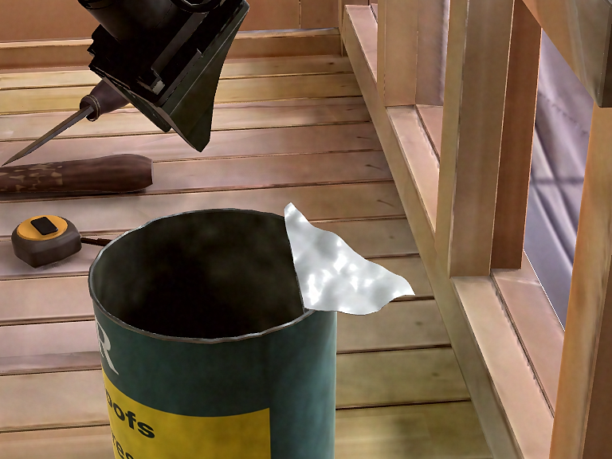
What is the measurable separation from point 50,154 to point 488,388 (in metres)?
0.709

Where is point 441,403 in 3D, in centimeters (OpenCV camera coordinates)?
(11.4, 14.7, 102.8)

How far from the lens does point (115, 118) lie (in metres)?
1.535

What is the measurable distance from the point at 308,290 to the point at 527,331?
25.6 centimetres

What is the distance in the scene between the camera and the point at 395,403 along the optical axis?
1030 mm

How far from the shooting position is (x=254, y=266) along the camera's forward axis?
93.5cm

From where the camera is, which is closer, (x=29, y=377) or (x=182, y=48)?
(x=182, y=48)

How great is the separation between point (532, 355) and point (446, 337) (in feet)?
0.543

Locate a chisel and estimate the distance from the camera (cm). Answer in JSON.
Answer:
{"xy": [92, 108], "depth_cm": 127.8}

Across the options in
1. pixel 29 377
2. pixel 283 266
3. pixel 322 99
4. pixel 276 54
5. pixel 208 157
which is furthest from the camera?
pixel 276 54

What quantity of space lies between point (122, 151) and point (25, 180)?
0.489ft

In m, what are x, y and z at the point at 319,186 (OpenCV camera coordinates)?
(0.016, -0.048, 1.368)

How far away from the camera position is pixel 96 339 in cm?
111.7

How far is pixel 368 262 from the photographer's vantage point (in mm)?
841

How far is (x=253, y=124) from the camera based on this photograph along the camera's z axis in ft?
4.964

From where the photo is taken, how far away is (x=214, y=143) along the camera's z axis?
1.470 metres

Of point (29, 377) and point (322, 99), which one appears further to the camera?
point (322, 99)

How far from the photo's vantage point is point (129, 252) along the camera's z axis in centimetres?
89.5
